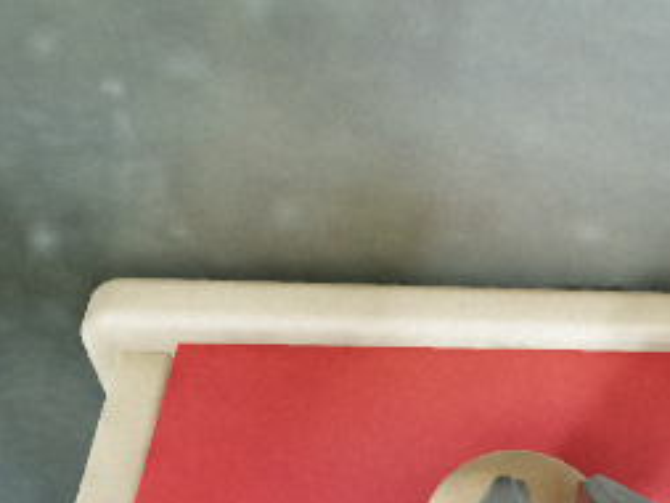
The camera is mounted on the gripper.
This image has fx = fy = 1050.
Question: For the surface at (398,91) and the surface at (27,319), whose distance to the camera is larger?
Answer: The surface at (27,319).

Question: In the actual world, the surface at (432,266) is how far from the surface at (27,319) in cm?
Answer: 7.6 centimeters.

Question: How much distance lies between the surface at (279,374) and the surface at (9,231), point to point in cm?
Answer: 5.1 centimeters.

Question: Depth of the surface at (279,374) from the viewer in cm?
Answer: 17.1 centimeters.

Question: Let me check the distance from the surface at (417,258) to the surface at (398,91). Use cm.
Answer: 3.4 centimeters.

Question: Depth reading at the surface at (417,258) in cm?
Answer: 17.4 centimeters.

Question: Please tell me the depth of the surface at (9,231) as seen from the camera. Use cm.
Answer: 18.1 centimeters.

